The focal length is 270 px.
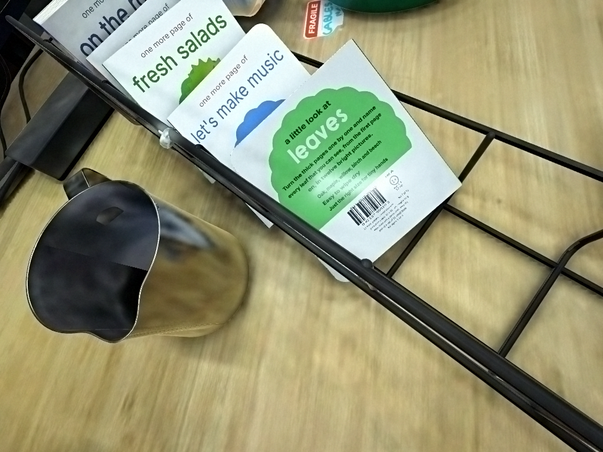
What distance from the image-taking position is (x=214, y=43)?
0.185m

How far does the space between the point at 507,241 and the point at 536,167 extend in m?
0.056

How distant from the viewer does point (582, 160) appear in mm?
165

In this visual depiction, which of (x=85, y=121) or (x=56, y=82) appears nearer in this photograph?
(x=85, y=121)

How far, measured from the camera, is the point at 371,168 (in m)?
0.149

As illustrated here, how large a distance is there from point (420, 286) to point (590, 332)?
0.081 meters

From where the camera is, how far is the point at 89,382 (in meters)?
0.189

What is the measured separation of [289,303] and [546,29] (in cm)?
27.5

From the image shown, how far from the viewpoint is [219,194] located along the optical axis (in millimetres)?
218

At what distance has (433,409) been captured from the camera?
141mm

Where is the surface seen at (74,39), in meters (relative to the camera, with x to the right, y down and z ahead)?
(-0.149, -0.123, 0.178)

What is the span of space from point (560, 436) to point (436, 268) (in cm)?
8.6

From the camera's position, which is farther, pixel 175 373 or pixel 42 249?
pixel 175 373

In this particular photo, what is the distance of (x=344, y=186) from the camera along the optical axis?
5.88 inches

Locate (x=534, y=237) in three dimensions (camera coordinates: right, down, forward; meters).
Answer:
(0.136, 0.007, 0.157)

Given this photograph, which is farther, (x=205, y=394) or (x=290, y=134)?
(x=205, y=394)

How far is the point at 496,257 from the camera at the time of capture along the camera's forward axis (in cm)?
15.8
